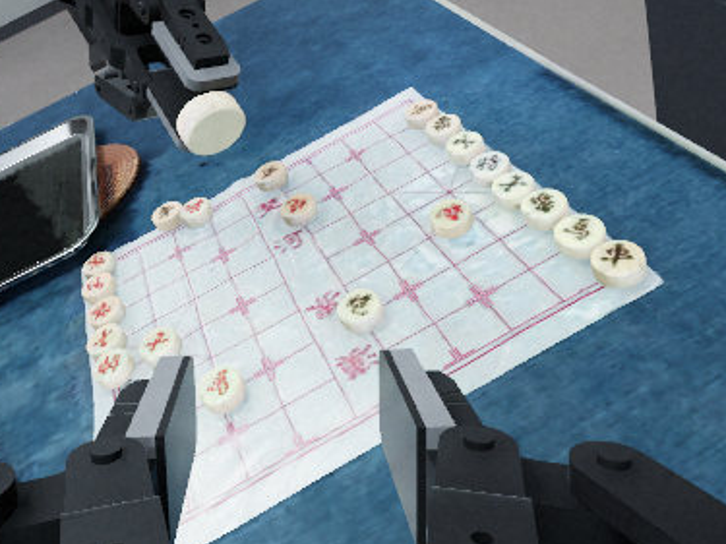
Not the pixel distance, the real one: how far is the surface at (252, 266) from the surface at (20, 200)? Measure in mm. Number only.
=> 308
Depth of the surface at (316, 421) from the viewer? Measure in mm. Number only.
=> 358
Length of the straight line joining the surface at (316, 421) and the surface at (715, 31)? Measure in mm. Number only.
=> 413
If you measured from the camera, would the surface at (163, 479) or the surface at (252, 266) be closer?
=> surface at (163, 479)
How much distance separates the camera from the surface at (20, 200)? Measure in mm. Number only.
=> 622
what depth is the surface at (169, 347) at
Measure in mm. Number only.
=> 412
